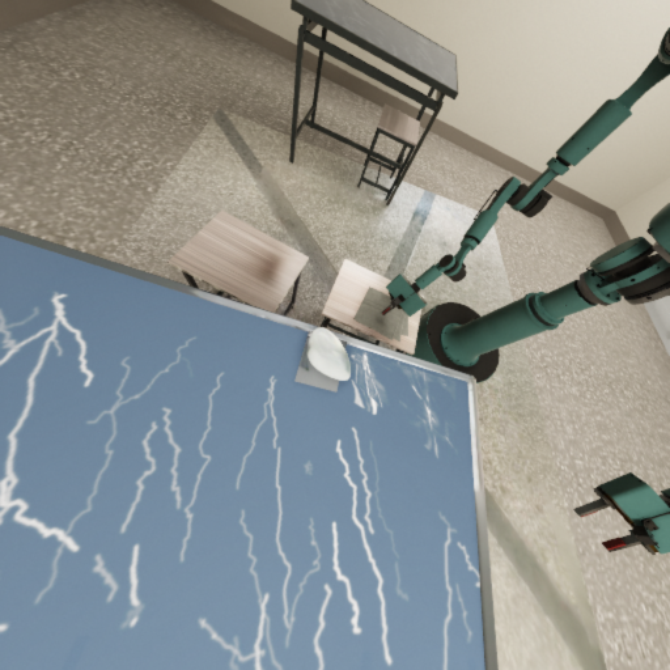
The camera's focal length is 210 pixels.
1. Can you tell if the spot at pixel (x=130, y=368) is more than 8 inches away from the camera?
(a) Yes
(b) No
a
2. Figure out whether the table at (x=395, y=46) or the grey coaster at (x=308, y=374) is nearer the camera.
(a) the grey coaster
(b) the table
a
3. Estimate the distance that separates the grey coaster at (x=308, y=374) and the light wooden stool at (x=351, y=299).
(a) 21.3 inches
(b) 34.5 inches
a
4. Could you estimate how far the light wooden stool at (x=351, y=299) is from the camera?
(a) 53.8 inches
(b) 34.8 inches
b
